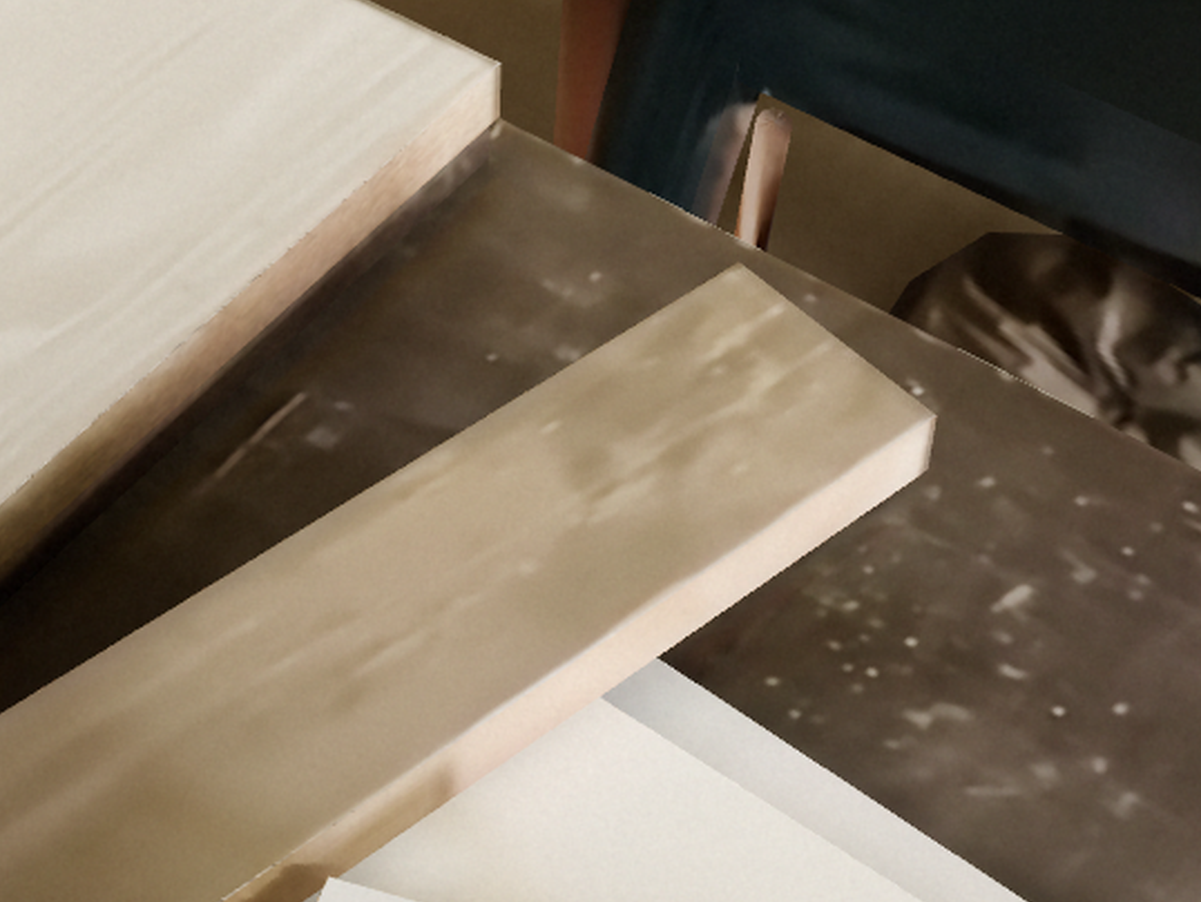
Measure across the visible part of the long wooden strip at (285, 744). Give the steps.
True size ≈ 6.1 cm
Edges: (194, 595), (358, 863)
Apparent size = √((358 − 194)² + (863 − 595)²) = 314 px
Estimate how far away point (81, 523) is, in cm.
64.8
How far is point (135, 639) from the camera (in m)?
0.56
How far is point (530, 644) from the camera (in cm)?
56.6
